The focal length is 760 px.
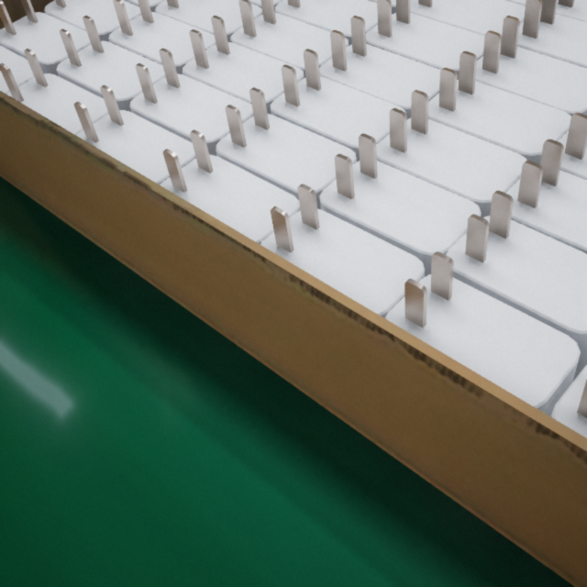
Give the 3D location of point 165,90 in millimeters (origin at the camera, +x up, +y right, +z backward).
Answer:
(83, -52, -311)

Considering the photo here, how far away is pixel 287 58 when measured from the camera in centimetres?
31.6

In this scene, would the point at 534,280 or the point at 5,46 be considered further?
the point at 5,46

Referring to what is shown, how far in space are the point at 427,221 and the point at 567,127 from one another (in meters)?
0.07

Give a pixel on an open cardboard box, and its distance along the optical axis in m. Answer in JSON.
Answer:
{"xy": [397, 374], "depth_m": 0.210}

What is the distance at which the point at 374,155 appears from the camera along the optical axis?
0.25 metres

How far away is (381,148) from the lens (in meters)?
0.27

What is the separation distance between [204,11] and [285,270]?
186mm

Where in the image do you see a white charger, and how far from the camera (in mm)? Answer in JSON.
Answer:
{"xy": [415, 136], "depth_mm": 272}

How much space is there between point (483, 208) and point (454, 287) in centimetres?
3.9

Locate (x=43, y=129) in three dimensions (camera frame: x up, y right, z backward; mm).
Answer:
(61, -93, -284)

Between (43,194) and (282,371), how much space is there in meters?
0.15

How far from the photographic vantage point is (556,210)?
0.24 metres

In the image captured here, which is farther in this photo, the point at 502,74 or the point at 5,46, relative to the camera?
the point at 5,46

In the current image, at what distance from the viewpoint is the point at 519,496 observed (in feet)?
0.67

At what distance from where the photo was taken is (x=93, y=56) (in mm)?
336

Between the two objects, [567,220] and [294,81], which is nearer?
[567,220]

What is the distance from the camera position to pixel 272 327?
0.25 m

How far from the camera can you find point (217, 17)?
313 mm
